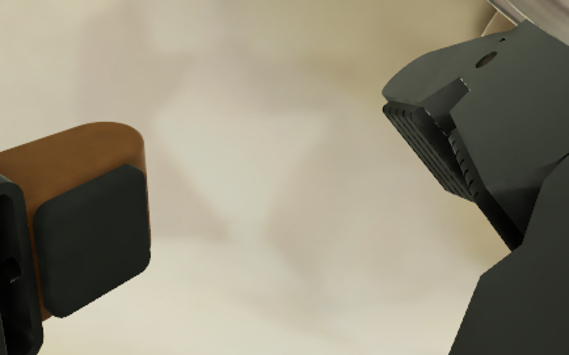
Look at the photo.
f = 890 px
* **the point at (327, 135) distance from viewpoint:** 134 cm
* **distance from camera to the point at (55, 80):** 121 cm
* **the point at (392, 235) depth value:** 149 cm
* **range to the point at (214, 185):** 136 cm
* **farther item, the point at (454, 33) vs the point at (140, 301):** the point at (140, 301)
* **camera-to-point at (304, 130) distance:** 133 cm
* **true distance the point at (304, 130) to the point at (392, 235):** 27 cm
